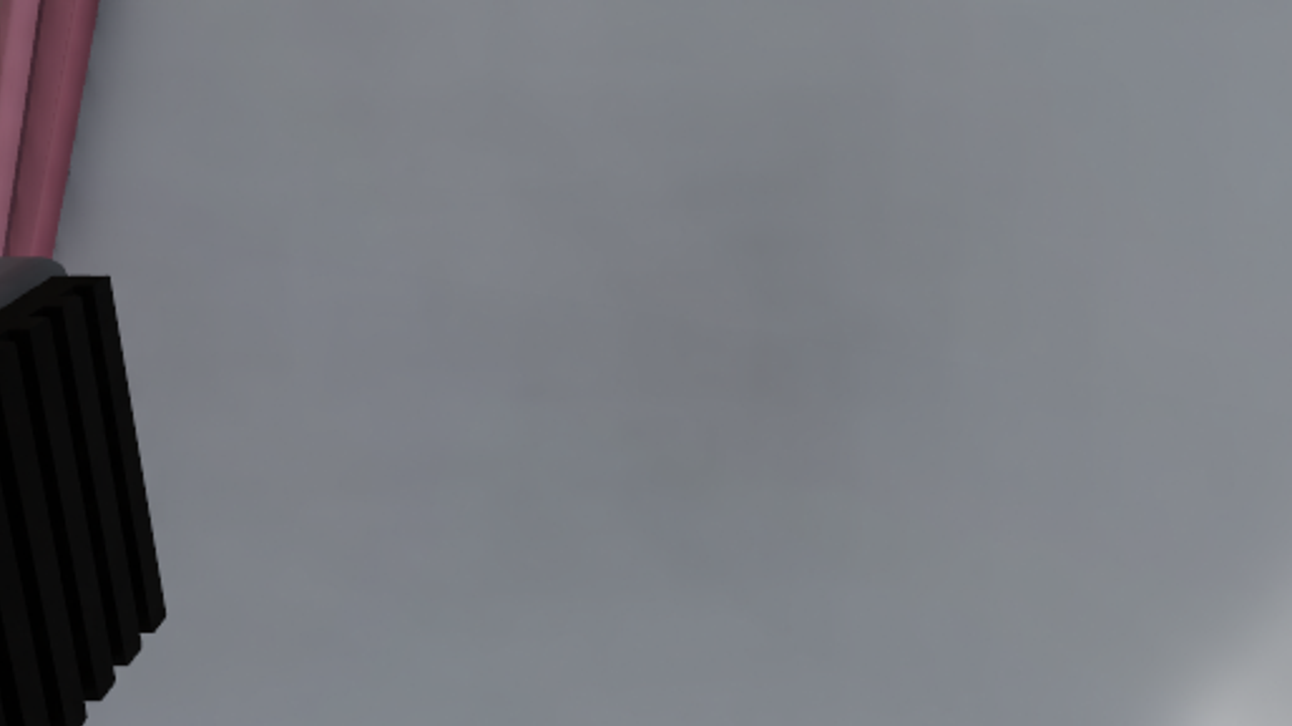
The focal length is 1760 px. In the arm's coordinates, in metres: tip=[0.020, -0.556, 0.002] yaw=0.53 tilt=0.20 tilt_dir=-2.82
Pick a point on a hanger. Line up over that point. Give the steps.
Hanger: at (3, 111)
Going straight down, the gripper lands at: (958, 175)
Gap right in the picture ~ -0.102 m
Gap up in the picture ~ 0.006 m
Picture right, in the arm's axes = (cos(yaw), sin(yaw)) = (cos(0.53), sin(0.53)) = (0.863, 0.506)
Picture up, in the arm's axes = (-sin(yaw), cos(yaw)) = (-0.506, 0.863)
Move = gap right * picture right + gap up * picture up = -0.102 * (0.863, 0.506) + 0.006 * (-0.506, 0.863) = (-0.091, -0.046) m
New position = tip + move = (0.020, -0.556) + (-0.091, -0.046) = (-0.071, -0.602) m
Length of the move = sqrt((-0.091)**2 + (-0.046)**2) = 0.102 m
Lined up to begin with (within 0.02 m)? 0.102 >= 0.02, so no
